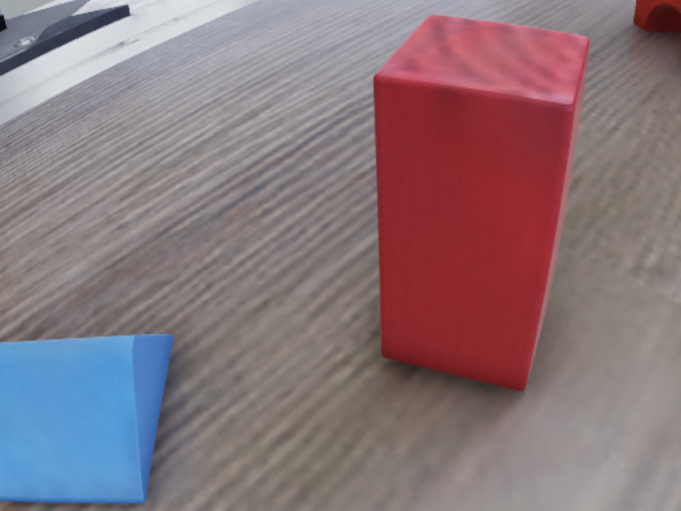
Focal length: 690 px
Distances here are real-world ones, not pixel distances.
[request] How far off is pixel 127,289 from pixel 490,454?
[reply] Close to 89 millimetres.
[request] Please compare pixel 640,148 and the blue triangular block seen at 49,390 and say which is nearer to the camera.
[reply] Going with the blue triangular block seen at 49,390.
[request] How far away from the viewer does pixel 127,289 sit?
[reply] Around 153 millimetres.
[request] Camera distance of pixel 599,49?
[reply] Looks like 250 millimetres.
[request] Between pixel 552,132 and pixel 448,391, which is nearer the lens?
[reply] Should be pixel 552,132.
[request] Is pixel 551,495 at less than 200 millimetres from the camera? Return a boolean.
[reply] true
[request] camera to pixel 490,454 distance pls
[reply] Around 113 millimetres.
